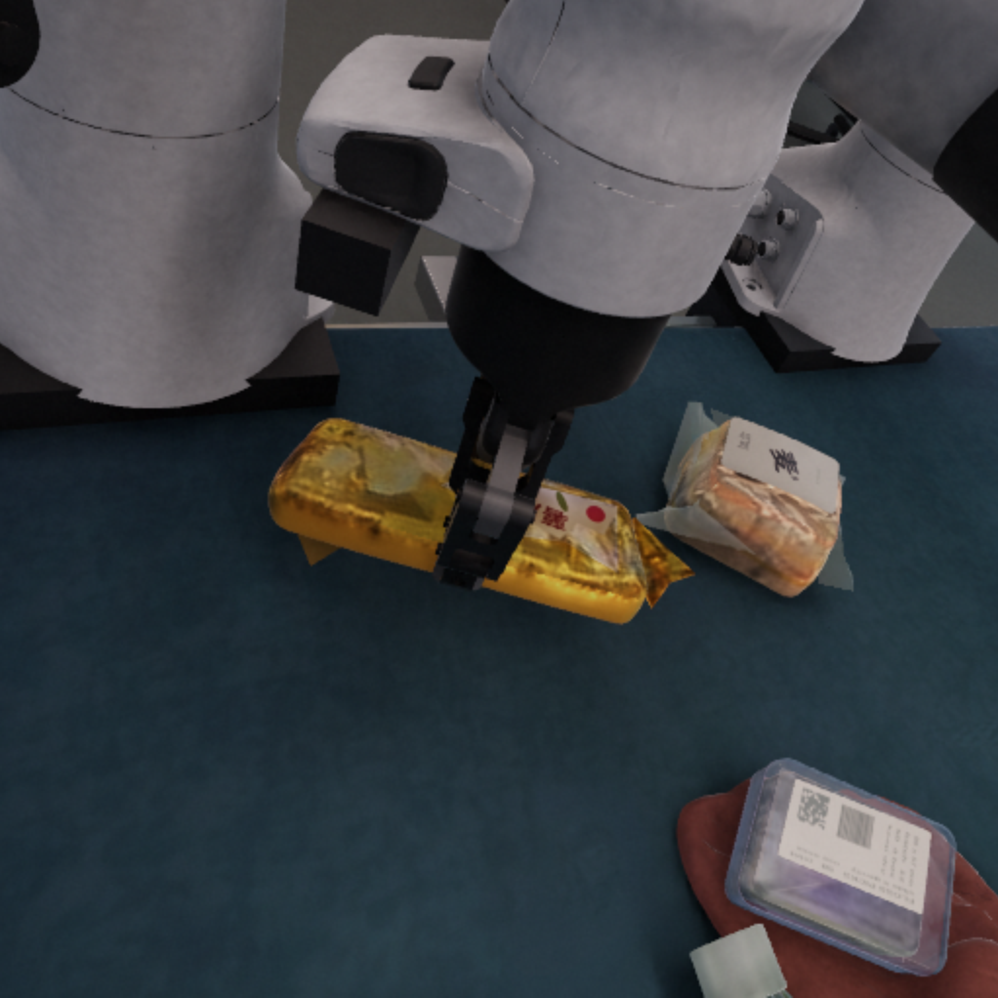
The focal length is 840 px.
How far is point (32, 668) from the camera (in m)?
0.34
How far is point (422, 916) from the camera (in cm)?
32.7
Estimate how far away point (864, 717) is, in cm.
45.8
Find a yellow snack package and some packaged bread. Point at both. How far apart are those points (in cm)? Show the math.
Yellow snack package: at (407, 483), depth ~ 36.9 cm
Packaged bread: at (727, 506), depth ~ 47.2 cm
Offset in the image plane ~ 15.8 cm
Depth offset = 47.2 - 36.9 = 10.3 cm
Distance = sqrt(offset in the image plane**2 + depth offset**2) = sqrt(15.8**2 + 10.3**2) = 18.9 cm
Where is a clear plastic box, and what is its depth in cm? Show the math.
Position in the image: (791, 846)
Opposite edges: (740, 822), (950, 910)
Size in pixels = sqrt((950 - 740)**2 + (910 - 822)**2) = 228 px
Actual size ~ 9.3 cm
Distance from the camera = focal length * actual size / size in pixels = 840 * 9.3 / 228 = 34.3 cm
